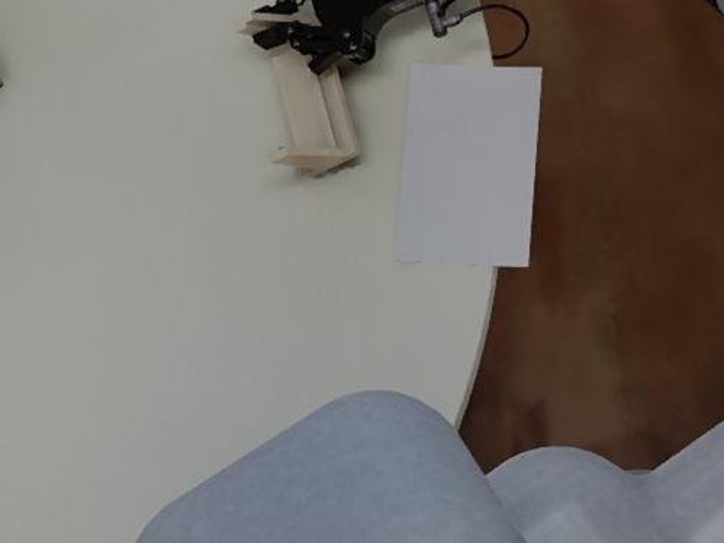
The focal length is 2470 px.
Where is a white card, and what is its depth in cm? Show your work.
Location: (476, 218)
Endpoints: (461, 264), (475, 66)
Size in pixels = √((475 - 461)² + (264 - 66)²) = 198 px
Real size ≈ 13.9 cm
Depth = focal length · real size / size in pixels = 2470 · 13.9 / 198 = 173.4 cm
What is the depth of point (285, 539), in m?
0.92
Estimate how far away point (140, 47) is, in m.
1.72
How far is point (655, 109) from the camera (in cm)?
244.9
